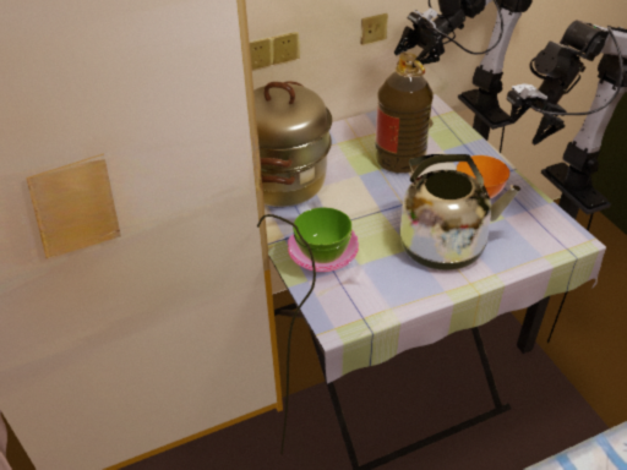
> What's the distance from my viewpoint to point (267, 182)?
6.2 feet
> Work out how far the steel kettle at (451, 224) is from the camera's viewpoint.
5.4 feet
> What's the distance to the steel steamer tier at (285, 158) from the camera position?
6.0 feet
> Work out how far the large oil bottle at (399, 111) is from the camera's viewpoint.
6.3 feet
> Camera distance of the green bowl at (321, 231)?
6.0 feet
